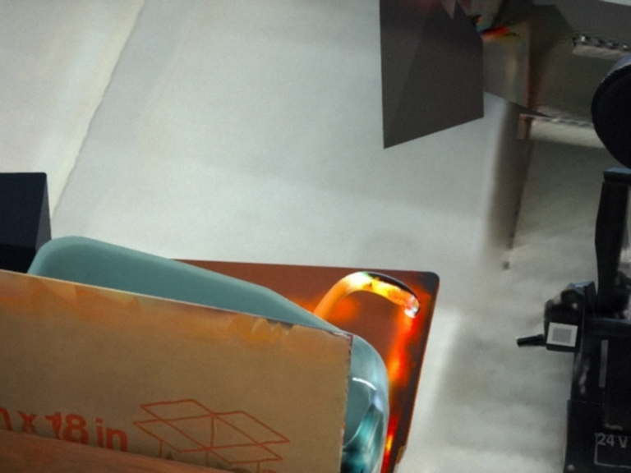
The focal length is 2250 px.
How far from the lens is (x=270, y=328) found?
213.1 cm

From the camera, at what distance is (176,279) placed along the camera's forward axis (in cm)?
239.5

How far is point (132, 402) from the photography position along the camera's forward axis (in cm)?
220.6

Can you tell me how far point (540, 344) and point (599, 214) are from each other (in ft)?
0.778

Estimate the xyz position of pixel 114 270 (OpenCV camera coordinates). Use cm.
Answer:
(-21.5, 3.7, 241.5)

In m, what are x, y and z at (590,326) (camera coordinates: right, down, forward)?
(0.384, 0.126, 3.150)

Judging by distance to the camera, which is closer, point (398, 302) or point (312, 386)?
point (312, 386)

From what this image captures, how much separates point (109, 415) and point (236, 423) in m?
0.130

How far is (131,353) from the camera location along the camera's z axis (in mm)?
2180

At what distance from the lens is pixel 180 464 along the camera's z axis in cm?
220.2

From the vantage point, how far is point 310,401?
2.155 meters

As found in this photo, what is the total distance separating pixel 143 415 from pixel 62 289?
152 mm

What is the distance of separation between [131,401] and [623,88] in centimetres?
90.5

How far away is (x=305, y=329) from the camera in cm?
212.2

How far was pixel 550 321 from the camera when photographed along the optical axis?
313.9 centimetres

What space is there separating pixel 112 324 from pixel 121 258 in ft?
0.797

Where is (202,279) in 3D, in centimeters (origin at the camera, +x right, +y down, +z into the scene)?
(-12.0, 4.6, 238.5)

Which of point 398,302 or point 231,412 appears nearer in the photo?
point 231,412

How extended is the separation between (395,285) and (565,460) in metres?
0.779

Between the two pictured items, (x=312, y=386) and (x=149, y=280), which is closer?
(x=312, y=386)

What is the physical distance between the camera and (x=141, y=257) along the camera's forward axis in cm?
239.8
